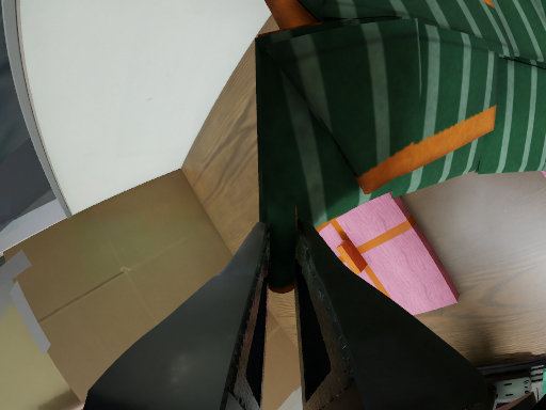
Which is the more faraway one, the spot at (511, 320) or the spot at (134, 170)? Reply in plain English. Ranking the spot at (511, 320) and the spot at (134, 170) by depth, the farther comes out as the spot at (134, 170).
what is distance of the spot at (270, 16) to the camera
Reply in plain English. From the lens, the spot at (270, 16) is about 354 mm away.
Which has the lower depth value, the spot at (57, 152) or the spot at (274, 109)? Reply in plain English. When the spot at (57, 152) and the spot at (274, 109) are compared by distance to the camera, the closer is the spot at (274, 109).
What depth does the camera see the spot at (122, 128) at? Reply in plain English. Relative to the camera, the spot at (122, 128) sits at a depth of 407 mm.
Say the depth of the spot at (397, 93). Reply in plain English. From the viewpoint of this photo, the spot at (397, 93) is 85 mm away.
Calculate the distance from the spot at (57, 152) to the spot at (122, 128). Reply in plain English. From the spot at (57, 152) to the spot at (122, 128) it is 130 mm.
